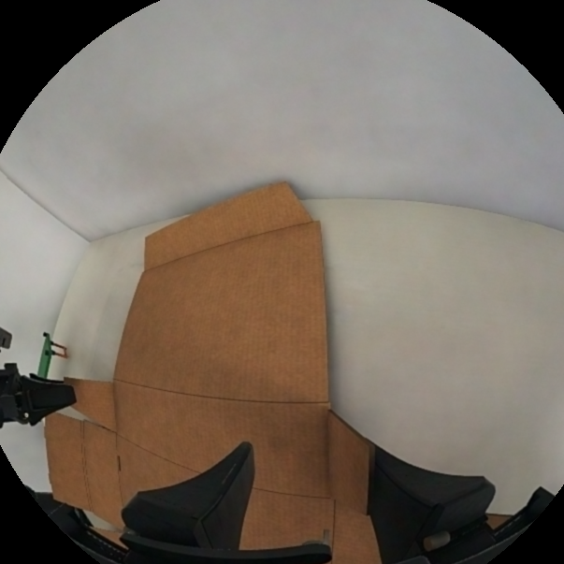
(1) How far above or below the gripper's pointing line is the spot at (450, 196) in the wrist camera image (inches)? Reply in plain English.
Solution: Offset is 7.5 inches up.
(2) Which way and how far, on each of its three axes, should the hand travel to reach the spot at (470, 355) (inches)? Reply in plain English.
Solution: Head 5.2 inches to the right, 1.5 inches up and 1.5 inches forward.
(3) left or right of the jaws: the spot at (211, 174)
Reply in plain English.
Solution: Should be left.
